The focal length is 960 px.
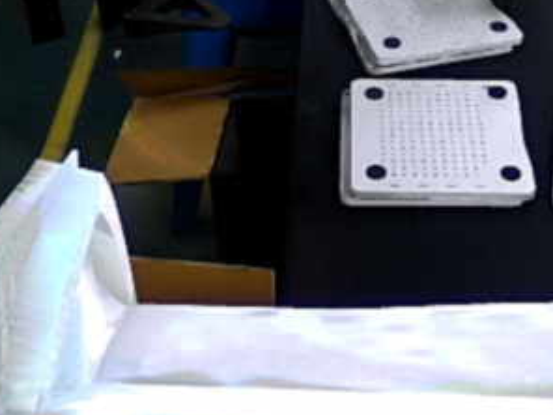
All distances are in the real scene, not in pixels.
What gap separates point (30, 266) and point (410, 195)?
265 millimetres

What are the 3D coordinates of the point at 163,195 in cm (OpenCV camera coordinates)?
(-19.5, -2.0, 167.4)

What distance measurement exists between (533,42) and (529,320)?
313 millimetres

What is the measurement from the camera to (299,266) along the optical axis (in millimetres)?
502

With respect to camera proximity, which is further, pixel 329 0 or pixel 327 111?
pixel 329 0

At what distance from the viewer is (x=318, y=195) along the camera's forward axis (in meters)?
0.543

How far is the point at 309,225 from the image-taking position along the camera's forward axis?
1.723 feet

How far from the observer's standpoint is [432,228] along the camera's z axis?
0.519 m

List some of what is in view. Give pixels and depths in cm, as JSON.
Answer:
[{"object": "white plate", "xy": [411, 30], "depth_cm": 64.4}]

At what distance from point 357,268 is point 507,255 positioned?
0.259ft

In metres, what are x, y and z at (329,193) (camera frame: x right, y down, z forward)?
(0.030, -0.008, 0.544)

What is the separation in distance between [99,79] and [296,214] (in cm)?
148.2

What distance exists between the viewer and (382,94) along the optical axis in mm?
587

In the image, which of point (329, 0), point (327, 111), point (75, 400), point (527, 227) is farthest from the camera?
point (329, 0)

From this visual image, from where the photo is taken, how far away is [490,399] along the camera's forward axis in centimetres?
32.3

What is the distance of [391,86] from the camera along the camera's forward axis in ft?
1.953

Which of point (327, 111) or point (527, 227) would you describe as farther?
point (327, 111)

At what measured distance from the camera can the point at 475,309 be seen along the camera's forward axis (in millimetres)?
402
